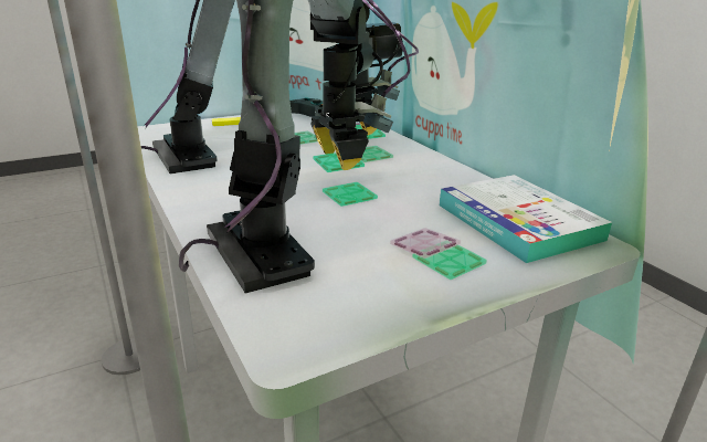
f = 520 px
### How far does the pink magnetic tile at (414,240) lie from the point of view of this shot?
0.77m

### In this image, which is closer: the spot at pixel (139,341) or the green magnetic tile at (456,259)?
the spot at pixel (139,341)

### Tell me the distance from the viewpoint to the spot at pixel (22,243).
2.25m

